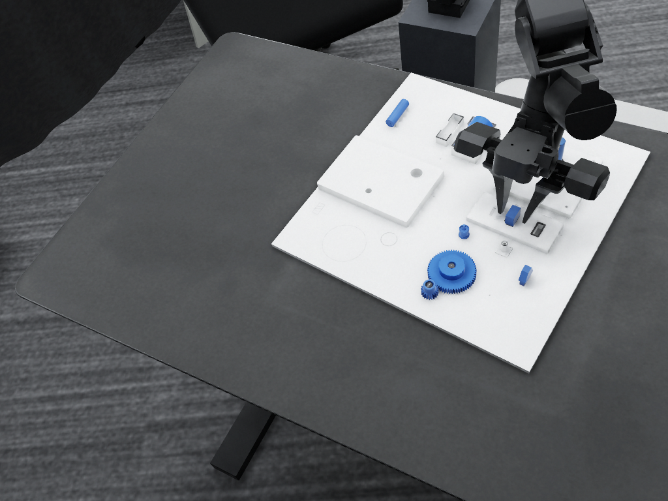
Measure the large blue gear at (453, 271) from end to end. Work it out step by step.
Real span: about 6.2 cm
Endpoints: (427, 271), (476, 271)
Apparent span = 476 - 427 = 49 px
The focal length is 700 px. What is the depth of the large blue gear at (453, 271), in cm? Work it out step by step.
Distance from the camera = focal length * real span / apparent span = 700 * 6.2 / 49 = 88.6 cm
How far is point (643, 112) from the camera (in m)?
1.705
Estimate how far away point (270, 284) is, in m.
0.945
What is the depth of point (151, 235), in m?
1.024
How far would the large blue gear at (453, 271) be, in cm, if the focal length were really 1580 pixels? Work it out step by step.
Distance from the camera = focal length * real span / apparent span = 1580 * 6.2 / 49 = 199.9 cm
